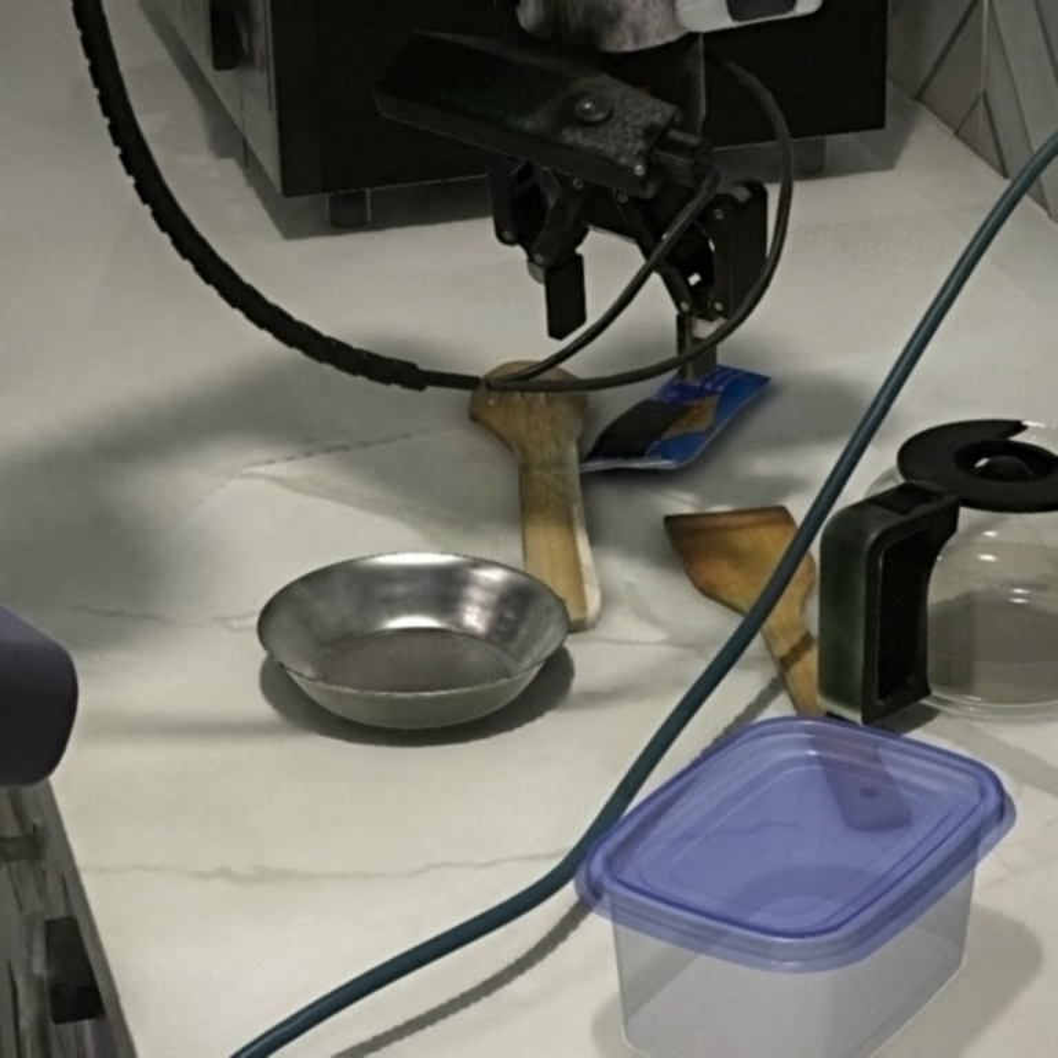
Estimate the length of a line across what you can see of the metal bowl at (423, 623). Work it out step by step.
Real size: about 13.0 cm
Edge pixels: (258, 640), (564, 640)
Size in the image = 564 - 258 = 306 px
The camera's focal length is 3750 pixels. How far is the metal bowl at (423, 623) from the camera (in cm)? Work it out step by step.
Depth = focal length * real size / size in the image = 3750 * 13.0 / 306 = 159.3 cm
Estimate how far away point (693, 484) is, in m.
1.79
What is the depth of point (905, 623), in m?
1.55
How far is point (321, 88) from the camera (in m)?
2.04
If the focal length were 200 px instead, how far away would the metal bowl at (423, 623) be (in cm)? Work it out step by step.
Depth = focal length * real size / size in the image = 200 * 13.0 / 306 = 8.5 cm
